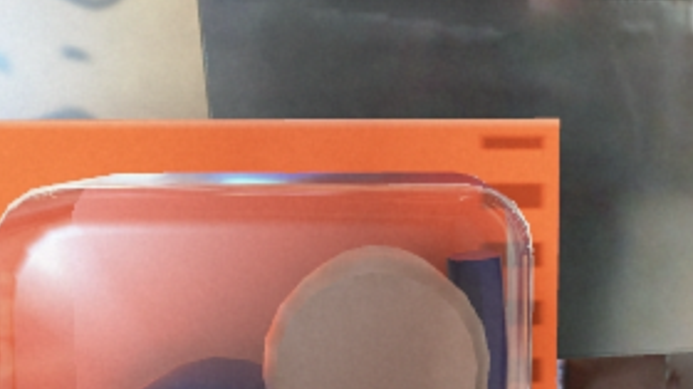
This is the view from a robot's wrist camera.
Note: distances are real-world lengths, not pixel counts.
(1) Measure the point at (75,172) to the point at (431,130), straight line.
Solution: roughly 54 millimeters
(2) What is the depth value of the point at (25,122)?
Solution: roughly 110 millimeters
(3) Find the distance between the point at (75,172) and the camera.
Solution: roughly 110 millimeters
